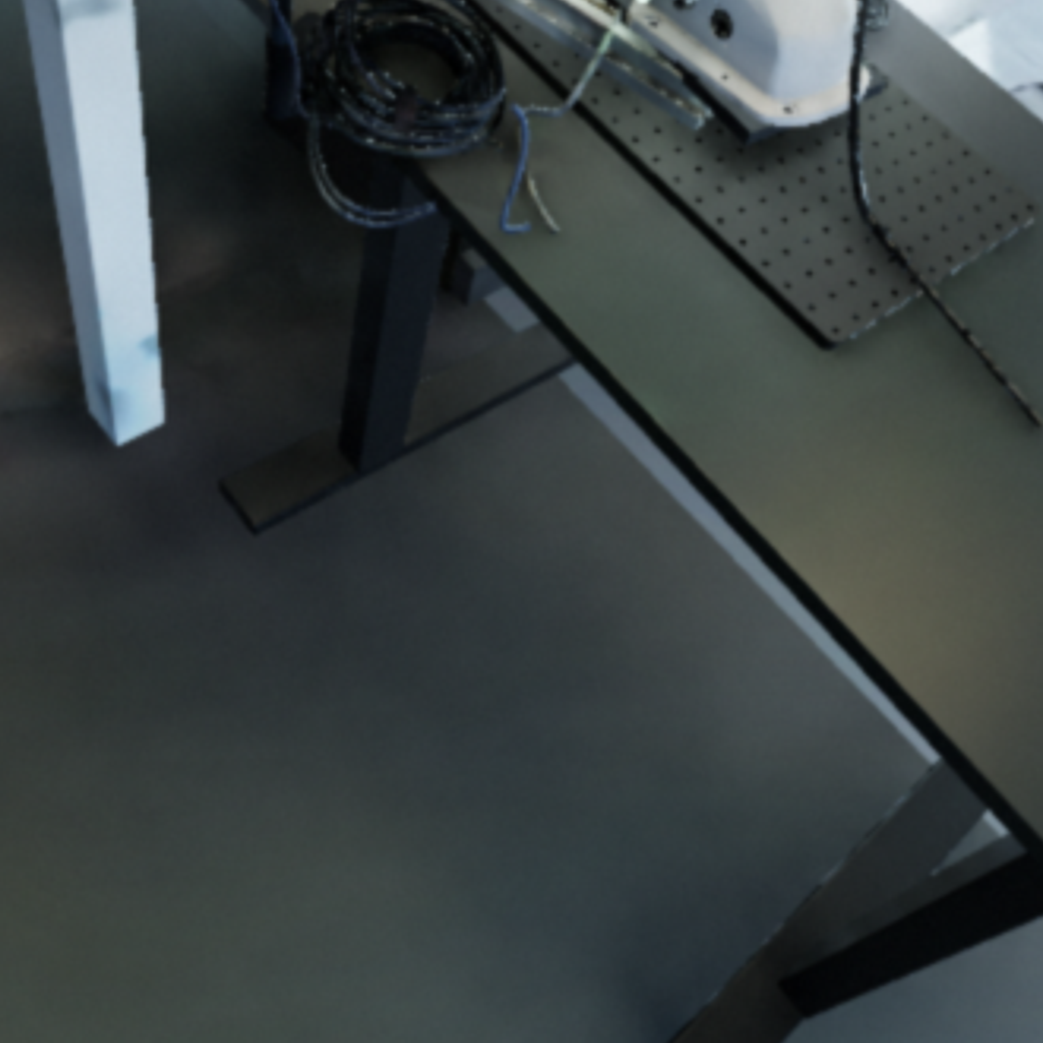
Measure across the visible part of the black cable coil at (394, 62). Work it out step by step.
Real span ≈ 15.3 cm
Edges: (319, 25), (502, 116)
Span in the image = √((502 - 319)² + (116 - 25)²) = 204 px
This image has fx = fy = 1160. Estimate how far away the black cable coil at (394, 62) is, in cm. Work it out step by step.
Depth = focal length × real span / span in the image = 1160 × 15.3 / 204 = 87.0 cm
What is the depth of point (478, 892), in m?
1.458
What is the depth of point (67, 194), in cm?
131.2
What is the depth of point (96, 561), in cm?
157.4
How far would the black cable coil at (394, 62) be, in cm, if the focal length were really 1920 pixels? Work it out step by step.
Depth = focal length × real span / span in the image = 1920 × 15.3 / 204 = 144.0 cm
